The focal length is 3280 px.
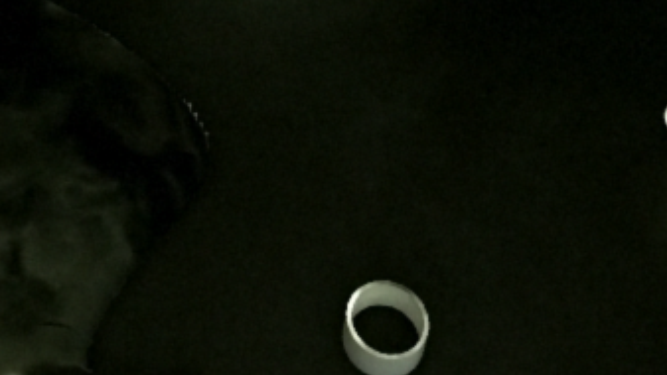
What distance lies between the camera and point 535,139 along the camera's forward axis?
140.49 inches

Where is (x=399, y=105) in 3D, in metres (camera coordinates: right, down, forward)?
(0.072, -0.089, 3.579)

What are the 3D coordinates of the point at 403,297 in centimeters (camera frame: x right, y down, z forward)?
(7.3, 11.4, 342.8)

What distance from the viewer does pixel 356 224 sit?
3505 millimetres

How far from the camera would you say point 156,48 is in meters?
3.597

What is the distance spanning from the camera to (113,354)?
134.42 inches

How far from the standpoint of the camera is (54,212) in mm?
3450

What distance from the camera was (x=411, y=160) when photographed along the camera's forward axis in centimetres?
354.7

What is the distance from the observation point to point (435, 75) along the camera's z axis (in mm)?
3600

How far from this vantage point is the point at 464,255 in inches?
137.58

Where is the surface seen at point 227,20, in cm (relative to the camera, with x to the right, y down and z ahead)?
(-11.6, -18.4, 361.9)

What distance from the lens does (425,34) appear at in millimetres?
3625
